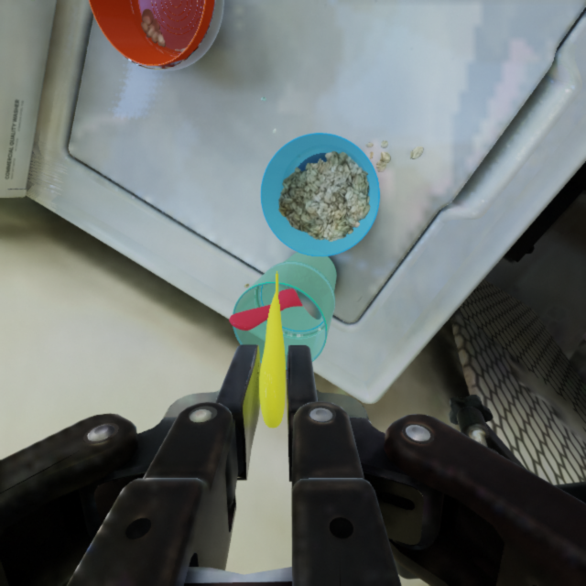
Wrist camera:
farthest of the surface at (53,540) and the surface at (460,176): the surface at (460,176)
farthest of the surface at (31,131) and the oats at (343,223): the surface at (31,131)
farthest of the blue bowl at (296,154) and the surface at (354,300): the surface at (354,300)
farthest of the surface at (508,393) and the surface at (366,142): the surface at (508,393)
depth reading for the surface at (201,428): 71 millimeters
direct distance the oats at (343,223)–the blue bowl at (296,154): 88 millimeters
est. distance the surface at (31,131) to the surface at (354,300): 453 millimeters
